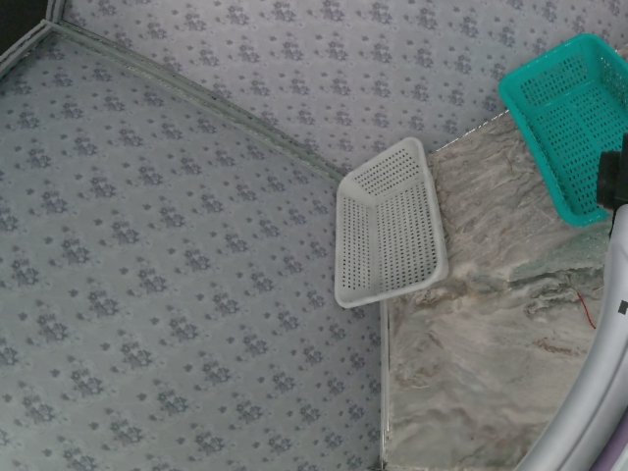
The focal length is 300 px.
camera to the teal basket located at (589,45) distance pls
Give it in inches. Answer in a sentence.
In this image, the depth of the teal basket located at (589,45) is roughly 12.9 inches.
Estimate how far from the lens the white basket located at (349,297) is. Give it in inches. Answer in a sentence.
The white basket located at (349,297) lies at roughly 25.5 inches from the camera.
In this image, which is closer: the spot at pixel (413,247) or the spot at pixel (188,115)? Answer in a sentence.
Of the spot at pixel (413,247) and the spot at pixel (188,115), the lower depth value goes to the spot at pixel (188,115).
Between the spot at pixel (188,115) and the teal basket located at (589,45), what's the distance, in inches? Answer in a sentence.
The estimated distance from the teal basket located at (589,45) to the spot at pixel (188,115) is 33.0 inches.
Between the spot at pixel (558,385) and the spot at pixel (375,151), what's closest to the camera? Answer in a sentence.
Checking the spot at pixel (558,385) against the spot at pixel (375,151), the one with less depth is the spot at pixel (558,385).
